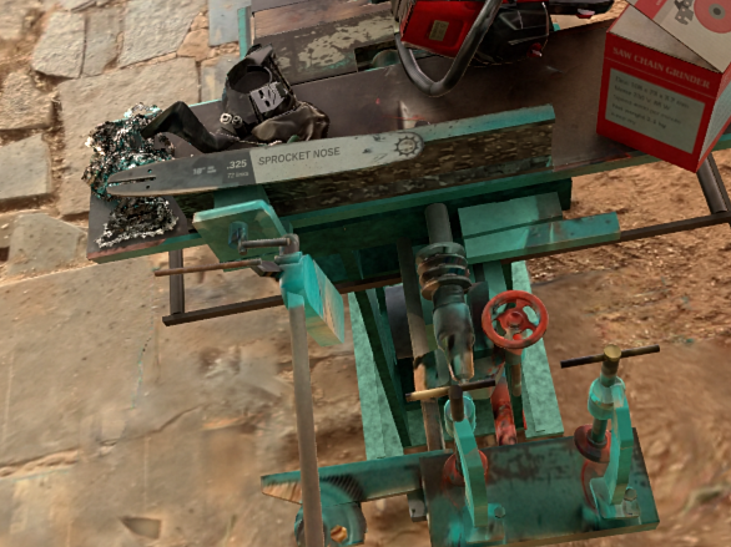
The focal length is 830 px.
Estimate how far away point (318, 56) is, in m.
1.623
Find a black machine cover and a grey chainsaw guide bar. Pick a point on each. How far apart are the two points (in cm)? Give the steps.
Black machine cover: pixel (256, 72), depth ≈ 161.3 cm
Grey chainsaw guide bar: pixel (285, 162), depth ≈ 134.4 cm
Offset across the image ≈ 25.5 cm
Depth offset = 161.3 - 134.4 = 26.9 cm
Straight-line distance = sqrt(offset across the image^2 + depth offset^2) = sqrt(25.5^2 + 26.9^2) = 37.1 cm
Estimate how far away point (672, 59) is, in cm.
120.4
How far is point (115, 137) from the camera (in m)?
1.618
